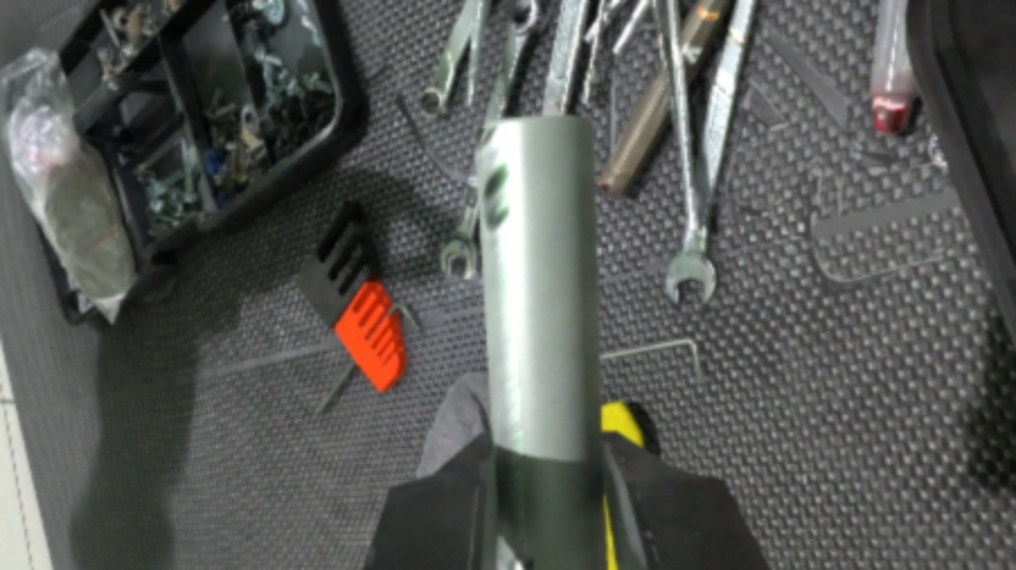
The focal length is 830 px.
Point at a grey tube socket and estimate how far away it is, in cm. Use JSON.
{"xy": [537, 458], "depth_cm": 12.3}
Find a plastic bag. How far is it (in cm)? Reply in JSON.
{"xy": [37, 125], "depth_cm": 54.8}
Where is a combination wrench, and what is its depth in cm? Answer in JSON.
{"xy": [681, 269], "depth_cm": 33.2}
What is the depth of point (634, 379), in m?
0.360
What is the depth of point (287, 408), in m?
0.520
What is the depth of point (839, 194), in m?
0.295
